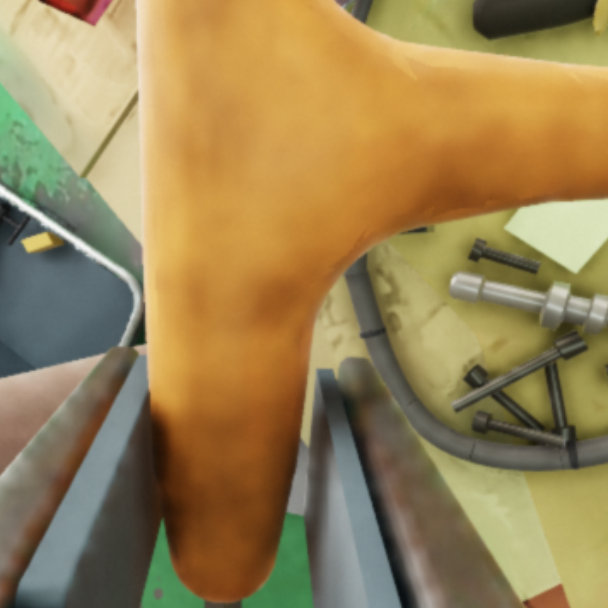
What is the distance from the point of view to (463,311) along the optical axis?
342 millimetres

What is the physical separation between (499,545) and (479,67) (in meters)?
0.335

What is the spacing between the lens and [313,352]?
14.73 inches

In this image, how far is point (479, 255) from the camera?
0.328 metres

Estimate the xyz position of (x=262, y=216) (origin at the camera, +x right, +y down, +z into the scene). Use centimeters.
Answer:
(-0.4, -0.7, 5.4)

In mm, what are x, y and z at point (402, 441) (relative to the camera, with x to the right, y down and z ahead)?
(8, 12, 57)

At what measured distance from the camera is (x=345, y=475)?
53mm

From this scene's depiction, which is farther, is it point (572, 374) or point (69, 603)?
point (572, 374)

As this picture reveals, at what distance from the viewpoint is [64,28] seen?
41.0 cm

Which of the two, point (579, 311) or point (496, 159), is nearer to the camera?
point (496, 159)

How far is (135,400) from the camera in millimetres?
62

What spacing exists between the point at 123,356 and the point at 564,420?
0.964 ft

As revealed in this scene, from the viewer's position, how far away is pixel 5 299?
51.85 inches

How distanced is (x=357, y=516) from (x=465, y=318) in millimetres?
305

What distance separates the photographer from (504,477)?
0.341 metres

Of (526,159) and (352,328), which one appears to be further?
(352,328)

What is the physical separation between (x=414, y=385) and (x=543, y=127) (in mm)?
305
